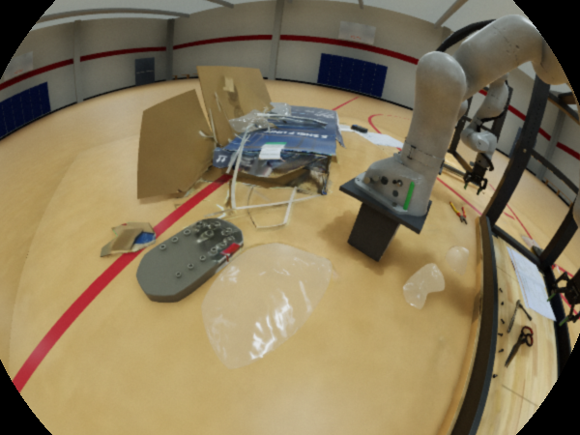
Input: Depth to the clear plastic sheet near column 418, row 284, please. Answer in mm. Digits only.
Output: 546
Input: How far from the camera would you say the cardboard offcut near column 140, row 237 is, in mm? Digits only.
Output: 561
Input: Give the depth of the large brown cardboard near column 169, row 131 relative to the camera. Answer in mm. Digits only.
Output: 702
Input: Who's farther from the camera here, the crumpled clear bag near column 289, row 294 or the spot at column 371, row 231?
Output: spot at column 371, row 231
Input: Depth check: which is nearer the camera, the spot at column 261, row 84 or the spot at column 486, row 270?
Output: spot at column 486, row 270
